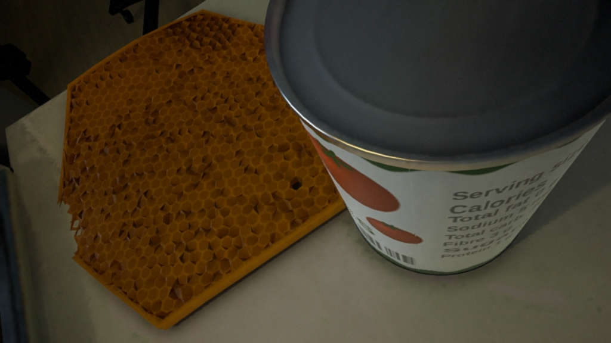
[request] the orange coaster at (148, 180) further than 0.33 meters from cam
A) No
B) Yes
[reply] A
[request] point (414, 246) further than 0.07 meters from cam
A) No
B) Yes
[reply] B
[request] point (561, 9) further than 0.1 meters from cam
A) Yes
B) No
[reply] B
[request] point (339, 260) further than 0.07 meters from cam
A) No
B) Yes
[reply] B
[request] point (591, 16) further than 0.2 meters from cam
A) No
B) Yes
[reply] A
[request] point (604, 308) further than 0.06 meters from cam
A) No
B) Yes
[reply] B
